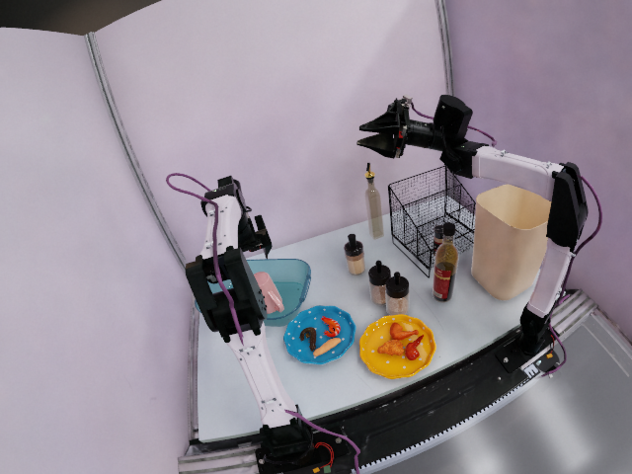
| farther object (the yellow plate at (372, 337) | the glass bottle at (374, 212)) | glass bottle |
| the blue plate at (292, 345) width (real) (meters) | 0.196 |
